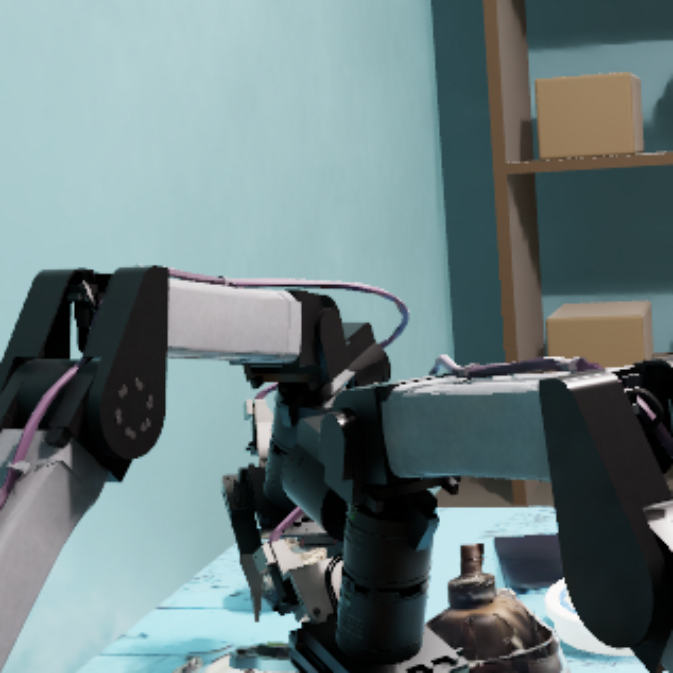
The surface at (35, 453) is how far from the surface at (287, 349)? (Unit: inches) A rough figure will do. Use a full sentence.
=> The distance separating the surface at (287, 349) and the surface at (35, 453) is roughly 10 inches.
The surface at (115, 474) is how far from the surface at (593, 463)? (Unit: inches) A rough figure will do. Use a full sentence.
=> The distance separating the surface at (593, 463) and the surface at (115, 474) is roughly 14 inches.
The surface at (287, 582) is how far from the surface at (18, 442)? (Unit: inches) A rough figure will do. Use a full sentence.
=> The distance separating the surface at (18, 442) and the surface at (287, 582) is roughly 9 inches.
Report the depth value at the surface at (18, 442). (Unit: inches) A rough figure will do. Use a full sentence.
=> The camera is separated from the surface at (18, 442) by 32 inches.
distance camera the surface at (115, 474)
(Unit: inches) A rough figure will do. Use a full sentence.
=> The image puts the surface at (115, 474) at a depth of 33 inches.
